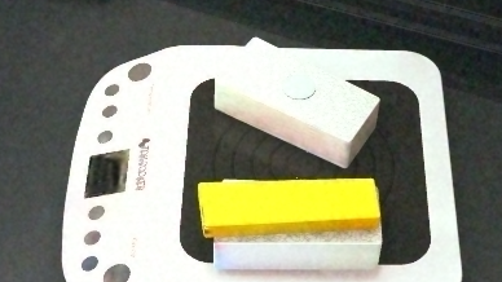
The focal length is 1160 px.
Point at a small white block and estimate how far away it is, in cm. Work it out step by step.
Location: (255, 251)
Endpoints: (213, 260), (381, 246)
Apparent size = sqrt((381 - 213)^2 + (260 - 246)^2) = 169 px
Real size: about 7.2 cm
Distance from the camera = focal length * real size / apparent size = 1160 * 7.2 / 169 = 49.4 cm
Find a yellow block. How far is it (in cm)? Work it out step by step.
Location: (308, 211)
Endpoints: (200, 210), (378, 203)
Apparent size = sqrt((378 - 200)^2 + (210 - 203)^2) = 178 px
Real size: about 7.6 cm
Distance from the camera = focal length * real size / apparent size = 1160 * 7.6 / 178 = 49.5 cm
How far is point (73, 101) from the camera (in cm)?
60.8
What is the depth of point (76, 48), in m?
0.63
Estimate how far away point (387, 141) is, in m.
0.56
